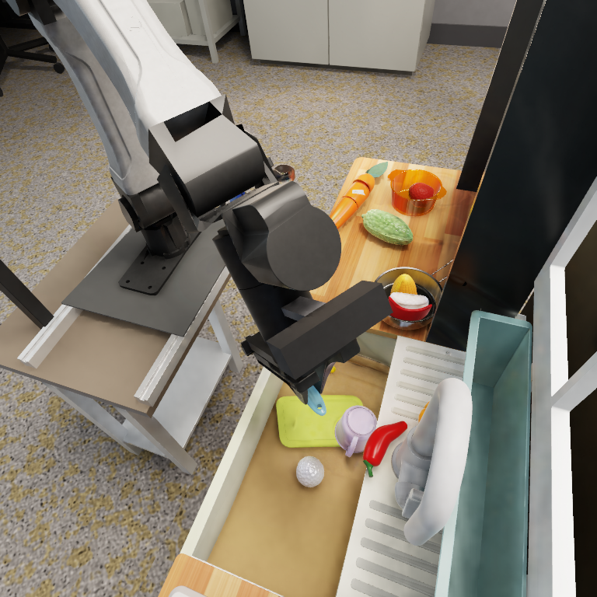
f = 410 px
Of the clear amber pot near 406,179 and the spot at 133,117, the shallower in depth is the spot at 133,117.
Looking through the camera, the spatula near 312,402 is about 0.437 m away.
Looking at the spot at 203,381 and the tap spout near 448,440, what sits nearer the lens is the tap spout near 448,440.
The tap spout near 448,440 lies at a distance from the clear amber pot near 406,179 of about 0.566 m.
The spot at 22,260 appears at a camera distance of 1.476 m.
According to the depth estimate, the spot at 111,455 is 1.017 m from the camera.
